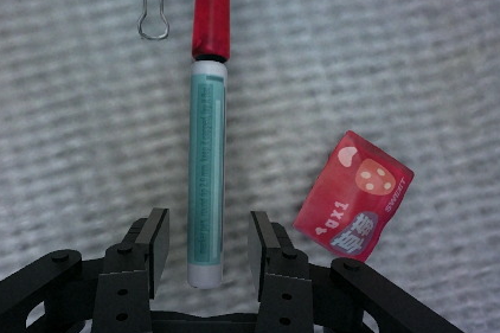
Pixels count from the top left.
Query: How far must I translate sideways so my jaws align with the red-capped marker at [212, 98] in cm?
Result: Right 0.2 cm.
Query: Please report the distance between the fingertips and the small red packet.
[A] 14.1 cm
[B] 7.6 cm
Result: [B] 7.6 cm
Query: With 3 cm more along my pointing direction, would I still be short of the red-capped marker at [212, 98]?
[A] No
[B] Yes
Result: [A] No
Query: left/right distance from the fingertips to pixel [388, 186]
[A] right 8.3 cm
[B] left 8.3 cm
Result: [A] right 8.3 cm
Query: Give me the side offset to pixel [200, 85], measured from the fingertips. Report lengths in cm.
Result: Left 0.3 cm.
Query: By how much should the gripper move forward to bring its tips level with pixel [327, 239] in cm?
Result: 1.0 cm.
Query: By how much, and which way, is pixel [327, 239] off to the side of the gripper?
[A] left 5.6 cm
[B] right 5.6 cm
Result: [B] right 5.6 cm
Query: What is the vertical displacement of the red-capped marker at [212, 98] from the gripper axis in the gripper's frame?
[A] up 5.8 cm
[B] down 5.8 cm
Result: [A] up 5.8 cm
